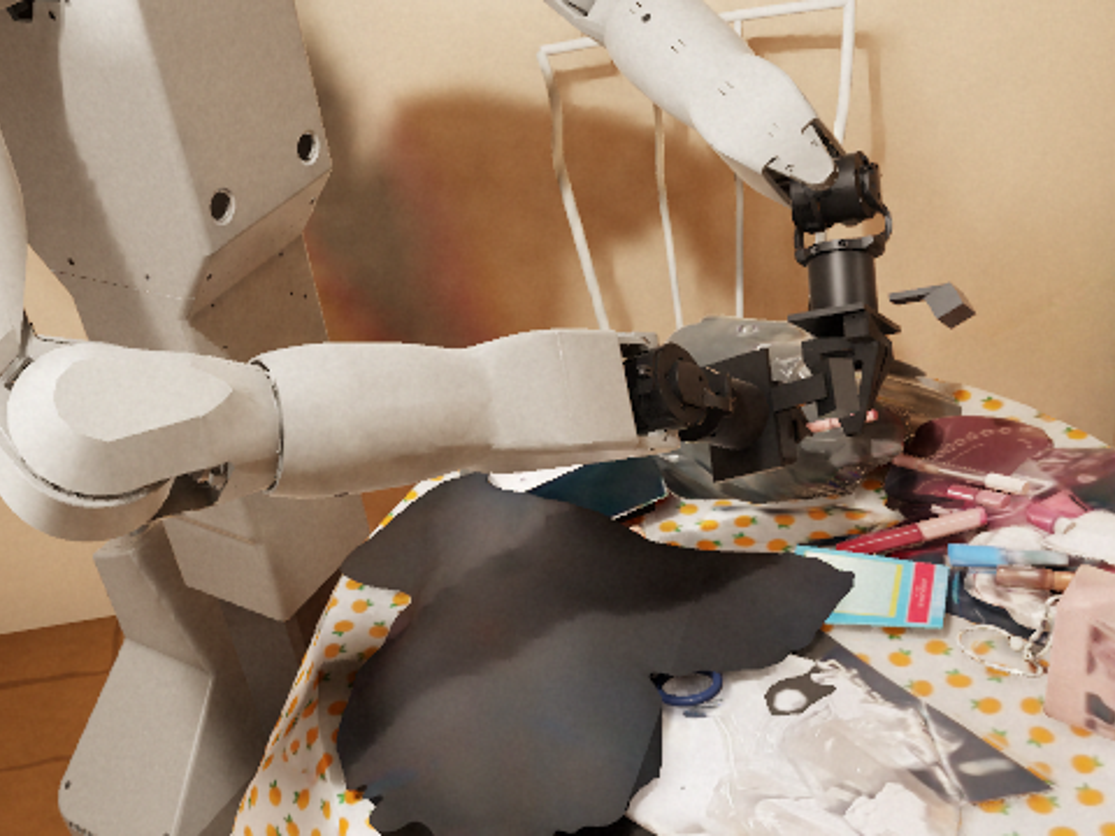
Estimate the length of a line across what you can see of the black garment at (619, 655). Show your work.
Real size ≈ 34.6 cm
Edge pixels: (374, 652), (785, 658)
Size in the image = √((785 - 374)² + (658 - 652)²) = 411 px
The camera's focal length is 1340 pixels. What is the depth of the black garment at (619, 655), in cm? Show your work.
Distance from the camera = focal length × real size / size in the image = 1340 × 34.6 / 411 = 112.8 cm
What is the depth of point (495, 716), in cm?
105.4
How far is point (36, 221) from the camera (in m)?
1.264
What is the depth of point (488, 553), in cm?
119.7
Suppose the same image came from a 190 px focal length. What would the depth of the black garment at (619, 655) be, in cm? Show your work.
Distance from the camera = focal length × real size / size in the image = 190 × 34.6 / 411 = 16.0 cm
